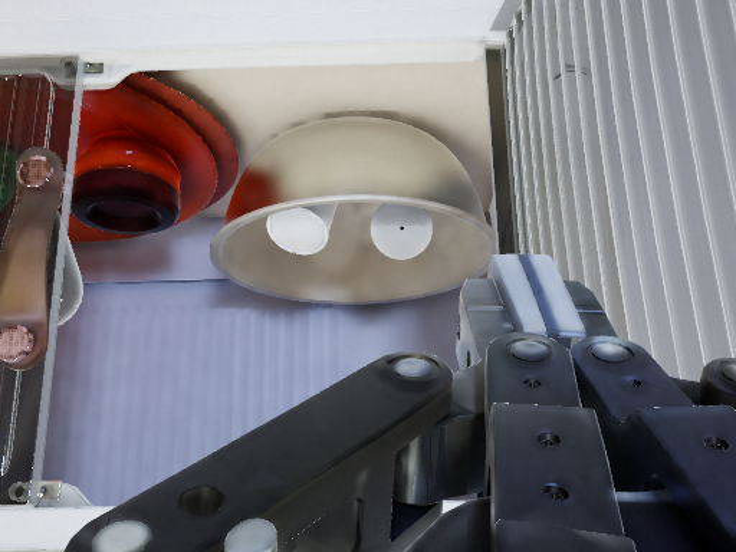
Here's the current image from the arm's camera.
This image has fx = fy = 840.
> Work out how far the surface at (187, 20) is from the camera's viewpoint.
15.3in
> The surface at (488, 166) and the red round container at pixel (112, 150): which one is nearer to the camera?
the red round container at pixel (112, 150)
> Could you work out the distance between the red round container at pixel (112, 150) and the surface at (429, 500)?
16.8in
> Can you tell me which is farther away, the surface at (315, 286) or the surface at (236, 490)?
the surface at (315, 286)
